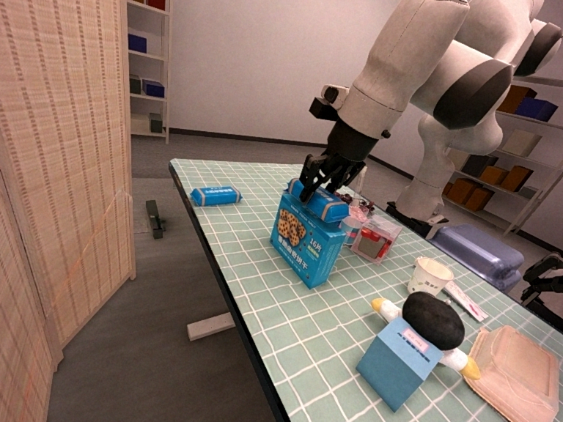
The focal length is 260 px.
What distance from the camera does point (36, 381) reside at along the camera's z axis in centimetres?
74.0

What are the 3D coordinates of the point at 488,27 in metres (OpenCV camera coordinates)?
(0.360, -0.319, 0.443)

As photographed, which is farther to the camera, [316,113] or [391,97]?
[316,113]

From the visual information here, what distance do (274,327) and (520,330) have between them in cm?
57.8

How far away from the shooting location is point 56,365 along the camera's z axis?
934mm

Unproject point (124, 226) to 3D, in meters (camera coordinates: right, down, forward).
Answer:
(-0.712, 0.068, 1.162)

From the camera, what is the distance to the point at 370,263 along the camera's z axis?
2.175ft

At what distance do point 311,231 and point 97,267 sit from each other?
0.986 m

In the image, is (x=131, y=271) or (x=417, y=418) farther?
(x=131, y=271)

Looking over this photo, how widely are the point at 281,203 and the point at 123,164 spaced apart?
0.808m

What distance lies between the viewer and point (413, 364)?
0.332 meters

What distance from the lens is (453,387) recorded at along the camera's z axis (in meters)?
0.412

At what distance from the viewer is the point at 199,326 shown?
3.913 feet

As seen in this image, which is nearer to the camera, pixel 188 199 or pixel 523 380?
pixel 523 380

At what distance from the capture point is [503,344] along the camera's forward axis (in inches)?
17.47

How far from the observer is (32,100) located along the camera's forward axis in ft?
2.060

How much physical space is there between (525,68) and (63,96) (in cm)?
115.3
